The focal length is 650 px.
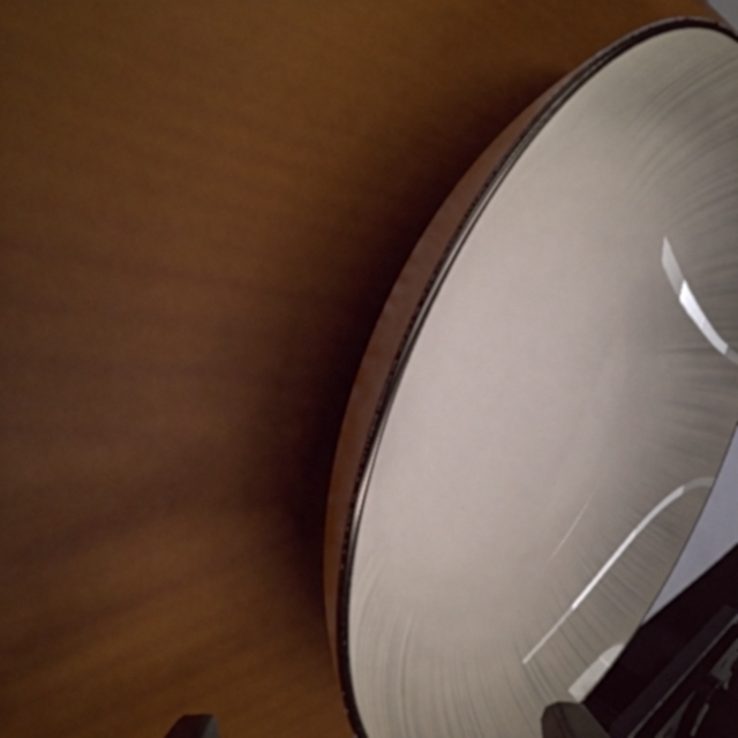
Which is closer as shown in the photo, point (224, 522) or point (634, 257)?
point (224, 522)

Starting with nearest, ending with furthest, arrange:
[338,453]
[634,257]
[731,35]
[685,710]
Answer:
1. [338,453]
2. [731,35]
3. [634,257]
4. [685,710]

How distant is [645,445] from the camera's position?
22.1 cm

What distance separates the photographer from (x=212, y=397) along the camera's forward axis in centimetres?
10.7

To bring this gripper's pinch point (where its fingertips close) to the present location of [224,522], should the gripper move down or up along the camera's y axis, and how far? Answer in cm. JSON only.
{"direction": "up", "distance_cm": 2.5}

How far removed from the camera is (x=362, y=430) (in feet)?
0.31

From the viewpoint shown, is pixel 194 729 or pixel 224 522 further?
pixel 224 522

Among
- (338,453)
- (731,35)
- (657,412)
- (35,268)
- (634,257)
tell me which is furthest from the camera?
(657,412)

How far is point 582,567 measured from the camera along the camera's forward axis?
21.3 centimetres

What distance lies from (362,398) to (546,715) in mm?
51

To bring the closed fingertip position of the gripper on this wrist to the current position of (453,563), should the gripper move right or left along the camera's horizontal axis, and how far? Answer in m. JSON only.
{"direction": "right", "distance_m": 0.020}

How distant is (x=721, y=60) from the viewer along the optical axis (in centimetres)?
13.9

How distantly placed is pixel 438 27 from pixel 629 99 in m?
0.05

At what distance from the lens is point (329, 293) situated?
117 mm

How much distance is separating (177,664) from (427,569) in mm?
63

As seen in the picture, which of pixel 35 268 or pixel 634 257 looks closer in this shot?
pixel 35 268

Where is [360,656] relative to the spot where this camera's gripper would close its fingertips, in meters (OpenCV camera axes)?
(-0.003, 0.005, 0.036)

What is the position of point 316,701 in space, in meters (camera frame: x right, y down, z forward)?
(-0.012, 0.078, 0.152)

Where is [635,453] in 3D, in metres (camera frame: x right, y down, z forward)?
(0.090, 0.029, 0.220)

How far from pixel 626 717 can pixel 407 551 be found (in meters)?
0.38

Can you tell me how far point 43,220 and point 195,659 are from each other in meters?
0.08

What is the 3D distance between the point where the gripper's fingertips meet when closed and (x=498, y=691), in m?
0.10

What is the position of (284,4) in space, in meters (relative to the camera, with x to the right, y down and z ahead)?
(-0.012, -0.053, 0.095)

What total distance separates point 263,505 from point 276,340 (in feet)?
0.10

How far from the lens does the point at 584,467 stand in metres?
0.21

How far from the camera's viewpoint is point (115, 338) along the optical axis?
0.09 m

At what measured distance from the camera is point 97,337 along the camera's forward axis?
0.297 ft
